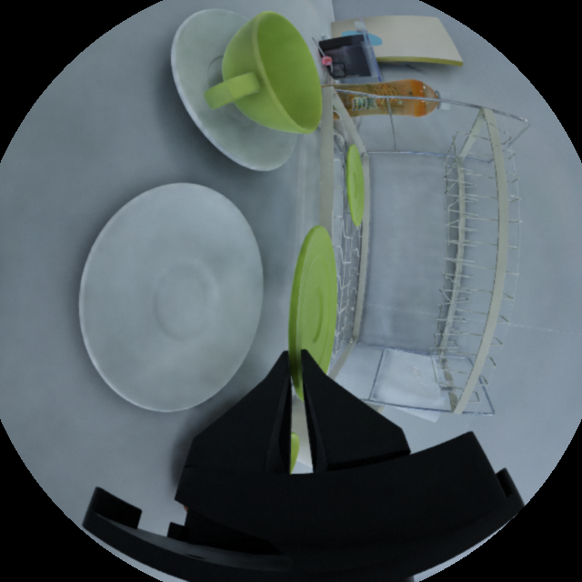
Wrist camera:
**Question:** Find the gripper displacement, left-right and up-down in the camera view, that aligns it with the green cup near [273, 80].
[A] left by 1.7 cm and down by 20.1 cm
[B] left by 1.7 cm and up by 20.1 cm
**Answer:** B

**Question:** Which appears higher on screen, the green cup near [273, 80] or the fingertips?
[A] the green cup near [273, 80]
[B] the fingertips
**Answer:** A

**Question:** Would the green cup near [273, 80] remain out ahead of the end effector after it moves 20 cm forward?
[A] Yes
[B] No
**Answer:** B

